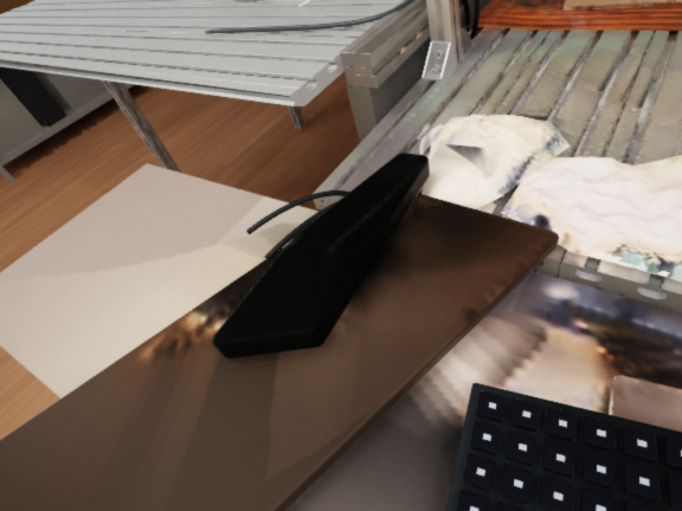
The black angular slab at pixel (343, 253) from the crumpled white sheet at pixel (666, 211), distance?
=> 0.244 meters
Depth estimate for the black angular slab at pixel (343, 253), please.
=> 0.308 meters
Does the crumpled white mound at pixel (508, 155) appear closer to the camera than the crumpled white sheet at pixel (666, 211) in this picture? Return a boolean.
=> false
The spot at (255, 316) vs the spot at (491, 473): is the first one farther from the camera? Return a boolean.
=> true
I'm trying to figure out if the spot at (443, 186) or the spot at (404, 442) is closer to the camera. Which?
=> the spot at (404, 442)
